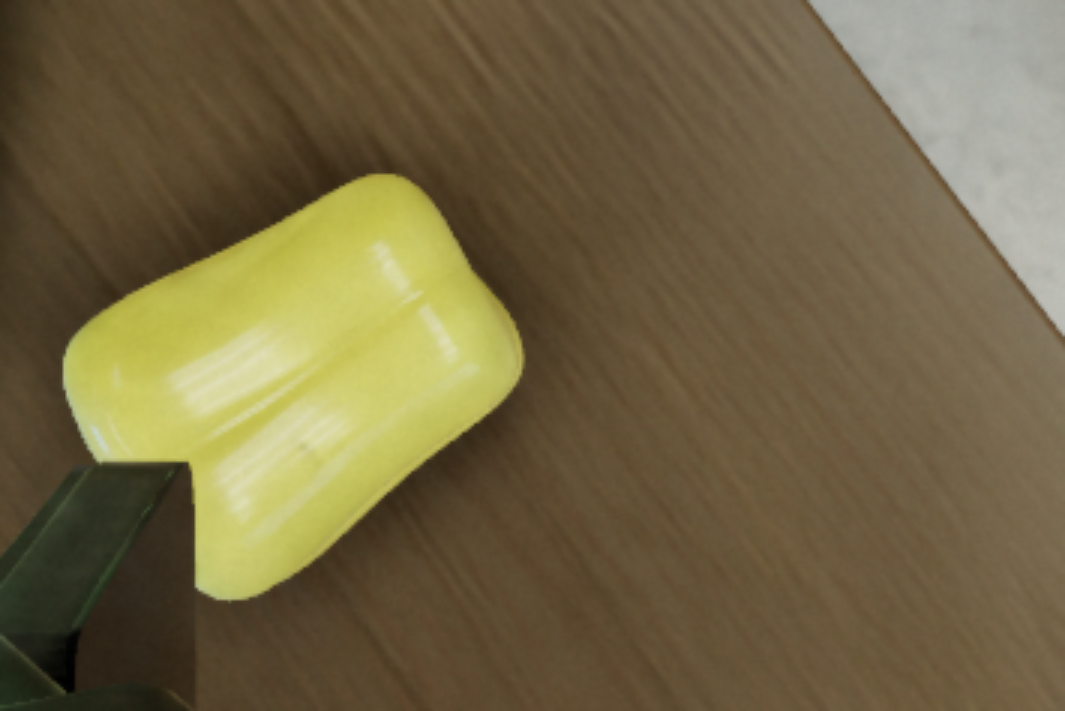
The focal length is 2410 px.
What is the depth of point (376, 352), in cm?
31.8
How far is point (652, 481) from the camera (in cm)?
35.6
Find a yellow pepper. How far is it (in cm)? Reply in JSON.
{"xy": [220, 364], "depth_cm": 31.5}
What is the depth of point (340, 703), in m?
0.36
